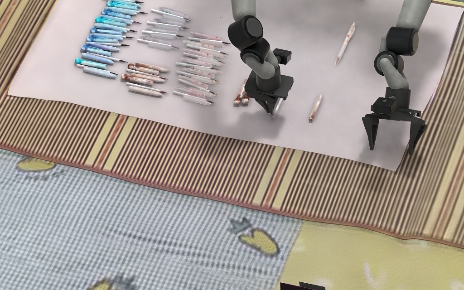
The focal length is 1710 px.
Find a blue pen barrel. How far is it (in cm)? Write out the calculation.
Pixel: (86, 56)
Opposite edges: (82, 54), (114, 62)
Size in pixels = √((114 − 82)² + (62 − 54)²) = 33 px
Actual size ≈ 8.6 cm
Depth = focal length × actual size / size in pixels = 1710 × 8.6 / 33 = 445.6 cm
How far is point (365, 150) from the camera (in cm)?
394.7
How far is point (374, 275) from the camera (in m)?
3.704
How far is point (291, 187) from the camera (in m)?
3.897
